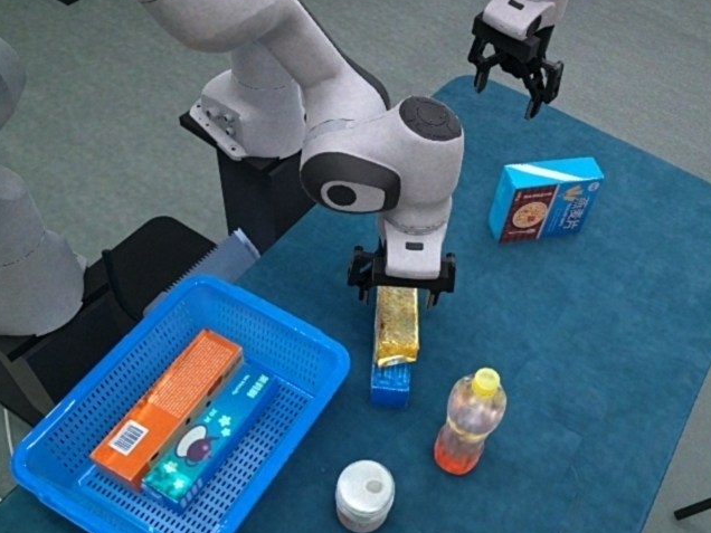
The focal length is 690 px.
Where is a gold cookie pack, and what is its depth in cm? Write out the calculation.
Pixel: (401, 338)
Edge pixels: (375, 326), (417, 327)
Span in pixels = √((417 − 375)² + (327 − 326)²) = 42 px
Physical span ≈ 6.2 cm
Depth = focal length × physical span ÷ span in pixels = 690 × 6.2 ÷ 42 = 101.9 cm
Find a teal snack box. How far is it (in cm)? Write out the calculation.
Pixel: (201, 457)
Edge pixels: (158, 502), (264, 369)
Span in pixels = √((264 − 158)² + (502 − 369)²) = 170 px
Physical span ≈ 21.6 cm
Depth = focal length × physical span ÷ span in pixels = 690 × 21.6 ÷ 170 = 87.7 cm
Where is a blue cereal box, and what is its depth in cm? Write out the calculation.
Pixel: (568, 183)
Edge pixels: (492, 205), (596, 194)
Span in pixels = √((596 − 492)² + (205 − 194)²) = 105 px
Physical span ≈ 17.9 cm
Depth = focal length × physical span ÷ span in pixels = 690 × 17.9 ÷ 105 = 117.6 cm
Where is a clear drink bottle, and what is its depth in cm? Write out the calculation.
Pixel: (479, 412)
Edge pixels: (447, 415), (488, 434)
Span in pixels = √((488 − 447)² + (434 − 415)²) = 45 px
Physical span ≈ 5.5 cm
Depth = focal length × physical span ÷ span in pixels = 690 × 5.5 ÷ 45 = 84.3 cm
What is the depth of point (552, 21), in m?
0.927
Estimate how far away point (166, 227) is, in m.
1.838
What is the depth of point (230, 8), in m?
0.576
